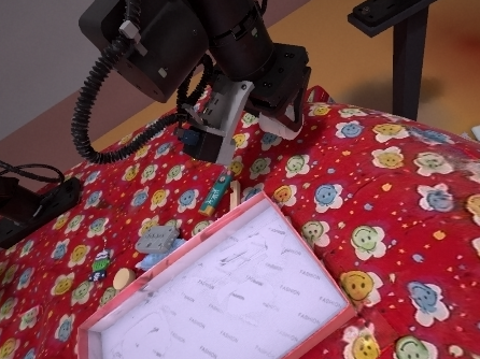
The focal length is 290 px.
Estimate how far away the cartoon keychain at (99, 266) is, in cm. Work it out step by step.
True size ≈ 4.7 cm
Edge pixels: (96, 280), (104, 250)
Size in the image = √((104 − 96)² + (280 − 250)²) = 31 px
Distance from the camera = focal length × true size ÷ size in the image = 290 × 4.7 ÷ 31 = 44.0 cm
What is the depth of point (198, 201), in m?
0.453
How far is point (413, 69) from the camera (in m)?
0.623
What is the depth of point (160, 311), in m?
0.365
